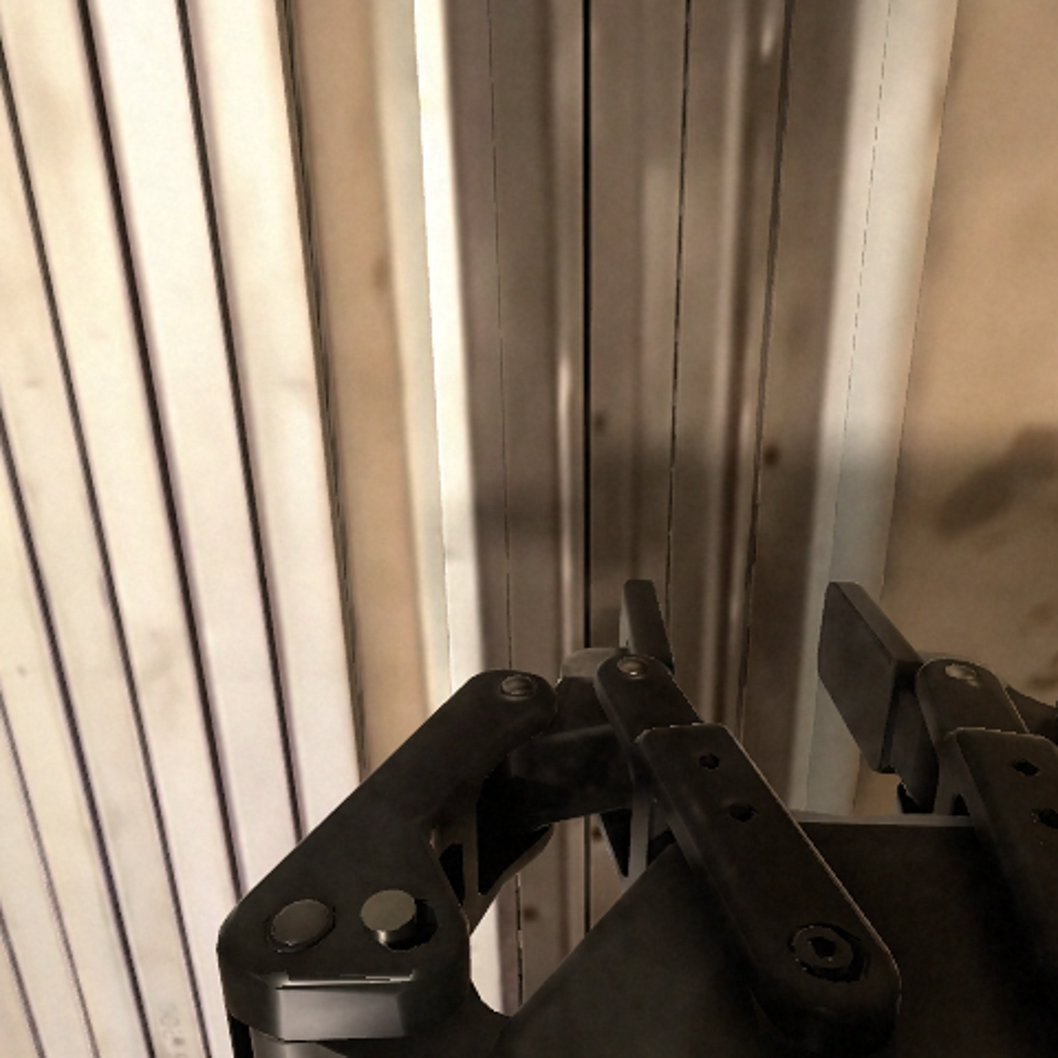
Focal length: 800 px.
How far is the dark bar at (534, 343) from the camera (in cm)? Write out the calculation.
Actual size ≈ 2.2 cm
Edge pixels: (500, 343), (584, 343)
Apparent size = 584 − 500 = 84 px
Depth = focal length × actual size ÷ apparent size = 800 × 2.2 ÷ 84 = 21.0 cm
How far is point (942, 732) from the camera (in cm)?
10.7
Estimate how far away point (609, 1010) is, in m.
0.070
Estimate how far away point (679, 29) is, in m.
0.185
